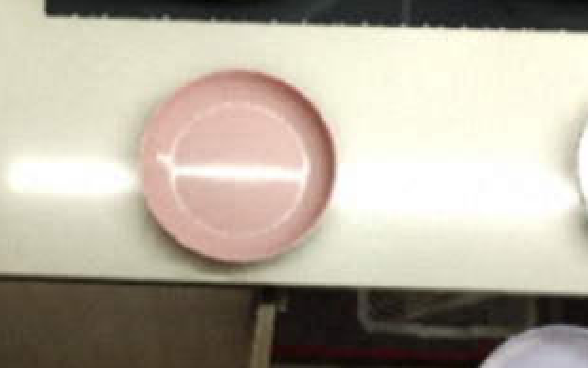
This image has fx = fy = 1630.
Find the depth of the surface at (467, 230). Answer in metres.
=> ~1.62 metres
Is the surface at (36, 334) in front of the surface at (551, 270), as seen from the camera? Answer yes or no.
=> no
Find the depth of the pink dish at (249, 175). Answer in metres.
=> ~1.62 metres
What depth would a depth sensor at the camera report for the surface at (192, 21) (metres)?
=> ~1.66 metres
Tell me the distance from the camera to the surface at (21, 31). Answer in metres.
=> ~1.65 metres
Please determine whether the surface at (179, 10) is closer to the camera than the surface at (384, 300). Answer yes or no.
=> yes
